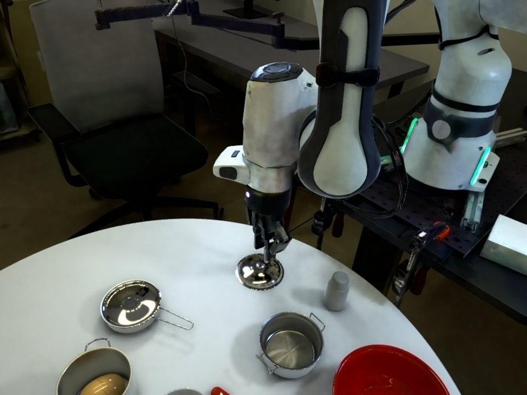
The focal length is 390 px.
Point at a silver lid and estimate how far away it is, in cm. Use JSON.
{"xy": [264, 274], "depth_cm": 74.3}
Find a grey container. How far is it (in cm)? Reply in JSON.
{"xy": [338, 301], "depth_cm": 68.3}
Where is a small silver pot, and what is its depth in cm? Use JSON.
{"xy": [294, 339], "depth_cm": 65.2}
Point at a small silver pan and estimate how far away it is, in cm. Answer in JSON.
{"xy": [123, 330], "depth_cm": 63.8}
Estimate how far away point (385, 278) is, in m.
0.862
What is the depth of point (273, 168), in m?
0.563
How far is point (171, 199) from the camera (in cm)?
187.0
